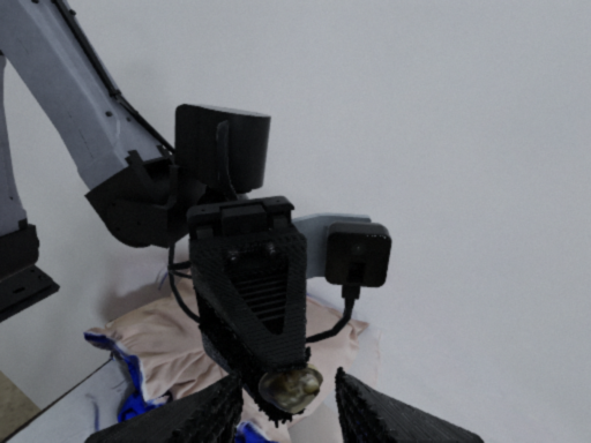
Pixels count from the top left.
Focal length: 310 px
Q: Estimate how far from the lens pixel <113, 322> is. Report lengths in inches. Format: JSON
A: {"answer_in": 20.4}
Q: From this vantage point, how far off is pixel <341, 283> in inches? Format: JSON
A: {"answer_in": 8.5}
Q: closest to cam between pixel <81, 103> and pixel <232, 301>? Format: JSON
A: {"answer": "pixel <232, 301>"}
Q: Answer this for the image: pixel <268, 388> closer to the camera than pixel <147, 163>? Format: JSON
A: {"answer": true}
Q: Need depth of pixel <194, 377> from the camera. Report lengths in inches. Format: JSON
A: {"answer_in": 15.4}
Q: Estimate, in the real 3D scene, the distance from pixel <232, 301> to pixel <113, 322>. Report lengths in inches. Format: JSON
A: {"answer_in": 18.8}
